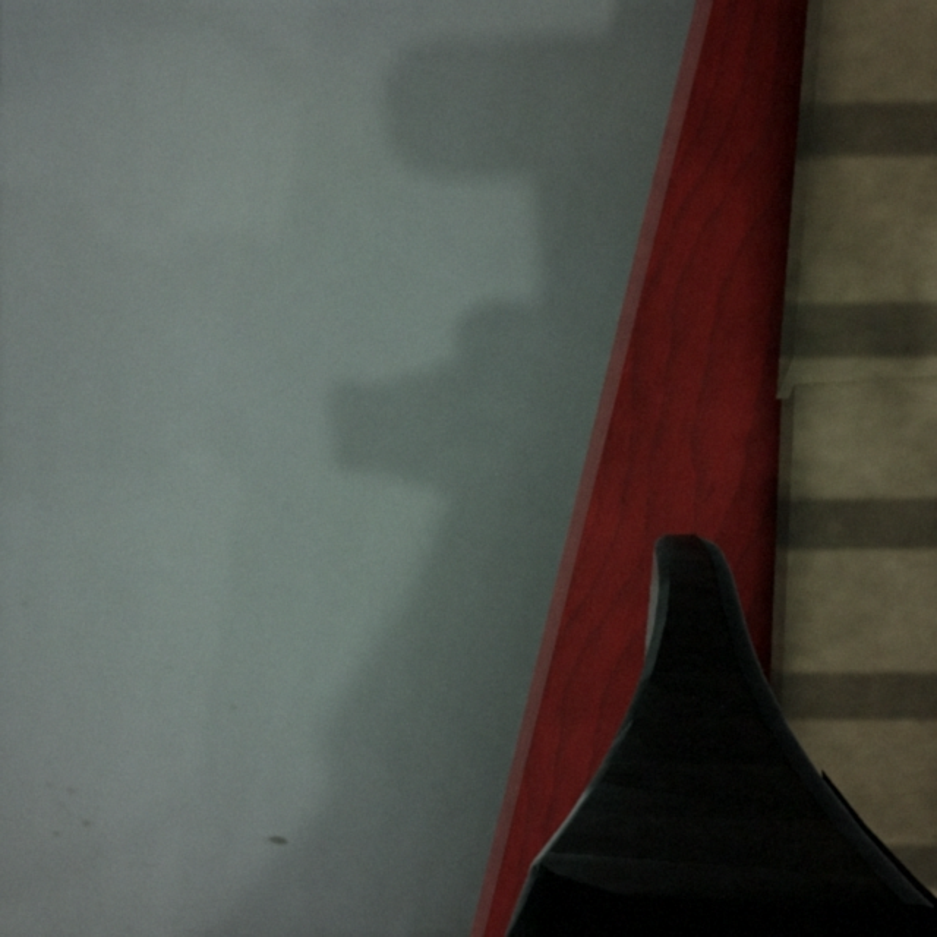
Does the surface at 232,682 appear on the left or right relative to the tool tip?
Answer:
left
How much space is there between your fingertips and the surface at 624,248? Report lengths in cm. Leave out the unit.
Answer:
13.4
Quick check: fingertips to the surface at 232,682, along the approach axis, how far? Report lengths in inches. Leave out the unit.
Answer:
4.2
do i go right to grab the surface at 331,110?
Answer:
No.
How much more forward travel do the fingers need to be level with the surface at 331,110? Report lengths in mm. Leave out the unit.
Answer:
142
